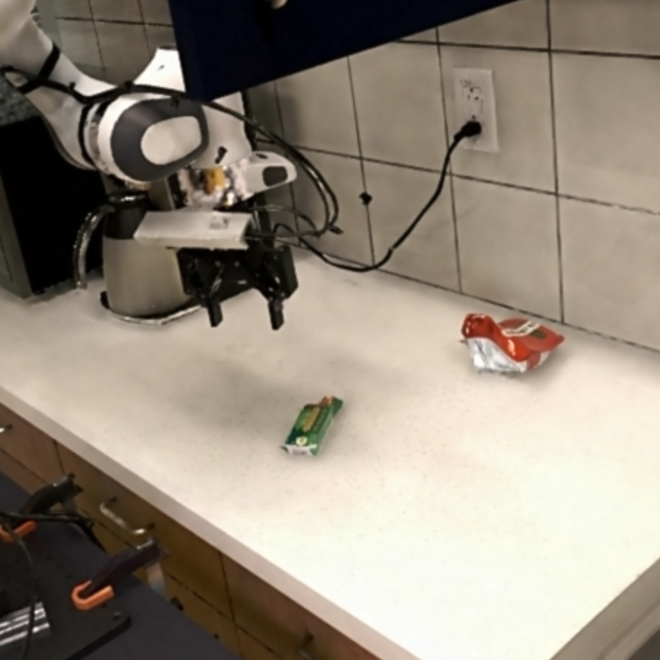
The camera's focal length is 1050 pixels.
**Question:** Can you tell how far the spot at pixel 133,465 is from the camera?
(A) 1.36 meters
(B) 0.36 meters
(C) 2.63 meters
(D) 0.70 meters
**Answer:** (A) 1.36 meters

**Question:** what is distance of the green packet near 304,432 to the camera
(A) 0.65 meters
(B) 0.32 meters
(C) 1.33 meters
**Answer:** (C) 1.33 meters

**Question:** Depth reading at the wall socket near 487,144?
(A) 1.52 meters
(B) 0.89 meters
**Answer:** (A) 1.52 meters

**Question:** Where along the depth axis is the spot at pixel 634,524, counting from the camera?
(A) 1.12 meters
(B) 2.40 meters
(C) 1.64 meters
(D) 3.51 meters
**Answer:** (A) 1.12 meters

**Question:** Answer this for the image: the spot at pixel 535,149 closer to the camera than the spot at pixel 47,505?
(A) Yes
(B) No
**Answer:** (B) No

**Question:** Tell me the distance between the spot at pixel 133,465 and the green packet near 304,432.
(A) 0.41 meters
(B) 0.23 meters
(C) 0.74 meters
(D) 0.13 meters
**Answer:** (B) 0.23 meters

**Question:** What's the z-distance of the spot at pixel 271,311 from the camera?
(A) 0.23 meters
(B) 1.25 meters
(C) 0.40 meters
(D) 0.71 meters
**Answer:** (B) 1.25 meters

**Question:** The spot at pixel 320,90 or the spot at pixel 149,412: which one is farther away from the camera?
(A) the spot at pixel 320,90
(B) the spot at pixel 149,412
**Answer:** (A) the spot at pixel 320,90

